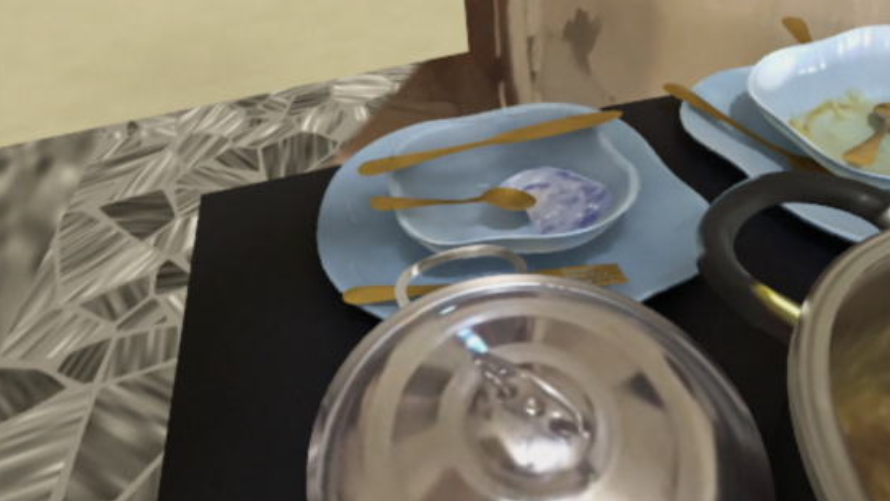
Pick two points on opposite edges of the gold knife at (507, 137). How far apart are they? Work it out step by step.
Physical span ~ 21.2 cm
Endpoints: (357, 171), (622, 112)
Apparent span = sqrt((622 - 357)**2 + (171 - 112)**2) = 271 px
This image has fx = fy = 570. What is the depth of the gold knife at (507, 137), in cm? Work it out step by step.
Depth = focal length * physical span / apparent span = 570 * 21.2 / 271 = 44.6 cm
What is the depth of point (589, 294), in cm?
28.4
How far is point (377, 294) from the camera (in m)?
0.35
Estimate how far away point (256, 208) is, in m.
0.48
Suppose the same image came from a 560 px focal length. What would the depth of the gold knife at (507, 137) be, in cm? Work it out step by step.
Depth = focal length * physical span / apparent span = 560 * 21.2 / 271 = 43.8 cm
